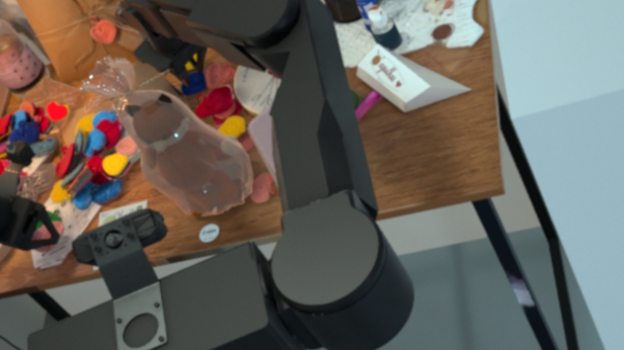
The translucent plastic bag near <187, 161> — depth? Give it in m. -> About 1.55 m.
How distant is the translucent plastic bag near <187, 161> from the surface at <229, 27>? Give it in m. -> About 0.22 m.
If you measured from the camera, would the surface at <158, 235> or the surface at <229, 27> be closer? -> The surface at <158, 235>.
